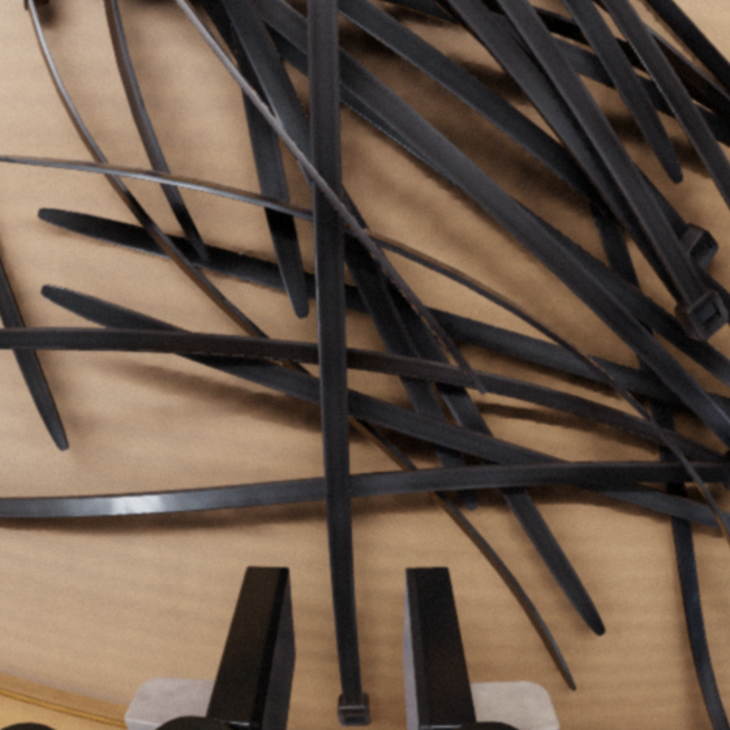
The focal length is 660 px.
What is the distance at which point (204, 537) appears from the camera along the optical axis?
13.5 centimetres

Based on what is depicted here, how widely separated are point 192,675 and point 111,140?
123 mm

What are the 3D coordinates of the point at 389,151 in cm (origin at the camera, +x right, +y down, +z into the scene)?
(0.4, -3.8, 11.4)

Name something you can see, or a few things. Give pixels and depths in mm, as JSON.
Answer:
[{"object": "zip tie", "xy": [336, 343], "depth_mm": 103}]

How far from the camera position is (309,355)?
0.354ft

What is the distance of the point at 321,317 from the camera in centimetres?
10.1

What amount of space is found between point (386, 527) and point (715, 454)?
0.231 feet

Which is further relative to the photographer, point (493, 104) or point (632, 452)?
point (632, 452)

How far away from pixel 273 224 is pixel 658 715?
0.525 feet

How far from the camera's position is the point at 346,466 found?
0.367ft

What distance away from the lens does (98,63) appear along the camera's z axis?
109 mm

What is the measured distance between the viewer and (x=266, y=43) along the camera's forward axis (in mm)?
91

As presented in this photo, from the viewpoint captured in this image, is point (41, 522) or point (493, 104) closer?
point (493, 104)

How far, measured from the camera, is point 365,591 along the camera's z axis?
0.138 meters

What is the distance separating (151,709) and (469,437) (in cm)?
7.1

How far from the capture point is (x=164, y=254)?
4.62 inches

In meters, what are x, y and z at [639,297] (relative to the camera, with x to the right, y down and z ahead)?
(0.050, -0.012, 0.113)
